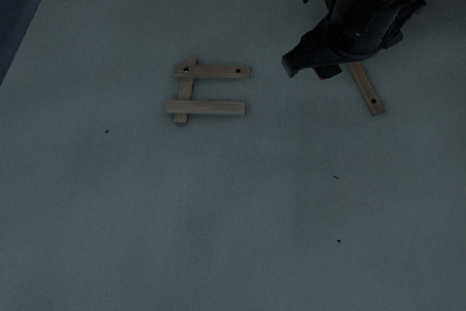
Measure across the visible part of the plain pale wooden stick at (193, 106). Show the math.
Real size ≈ 11.0 cm
Edge pixels: (165, 106), (245, 108)
Apparent size = sqrt((245 - 165)^2 + (108 - 106)^2) = 80 px
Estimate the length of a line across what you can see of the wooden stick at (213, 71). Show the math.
Real size ≈ 10.9 cm
Edge pixels: (173, 70), (250, 72)
Apparent size = sqrt((250 - 173)^2 + (72 - 70)^2) = 77 px
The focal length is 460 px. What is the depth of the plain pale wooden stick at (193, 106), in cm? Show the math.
Depth = focal length * real size / apparent size = 460 * 11.0 / 80 = 63.2 cm
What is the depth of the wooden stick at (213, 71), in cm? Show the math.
Depth = focal length * real size / apparent size = 460 * 10.9 / 77 = 65.1 cm
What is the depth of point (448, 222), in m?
0.526
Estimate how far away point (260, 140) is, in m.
0.605
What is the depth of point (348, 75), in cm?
64.1
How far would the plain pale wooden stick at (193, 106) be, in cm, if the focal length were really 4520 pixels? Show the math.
Depth = focal length * real size / apparent size = 4520 * 11.0 / 80 = 621.5 cm
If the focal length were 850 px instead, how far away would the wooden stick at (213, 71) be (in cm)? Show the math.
Depth = focal length * real size / apparent size = 850 * 10.9 / 77 = 120.3 cm
